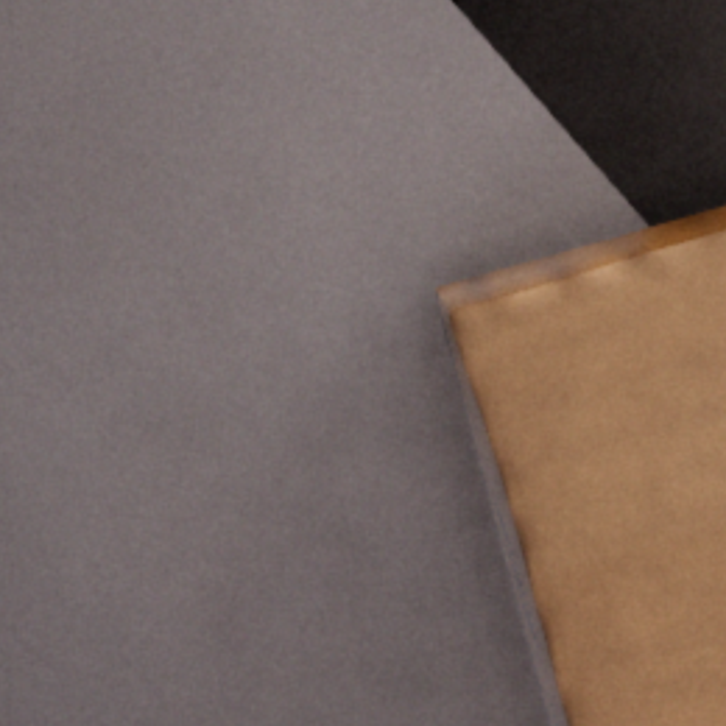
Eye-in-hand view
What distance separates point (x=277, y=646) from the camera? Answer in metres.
0.308m

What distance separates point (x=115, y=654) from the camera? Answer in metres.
0.310m

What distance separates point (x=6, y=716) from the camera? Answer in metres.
0.313m

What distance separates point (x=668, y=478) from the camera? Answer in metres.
0.172m

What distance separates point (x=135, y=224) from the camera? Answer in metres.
0.300m

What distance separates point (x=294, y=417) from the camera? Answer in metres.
0.302m

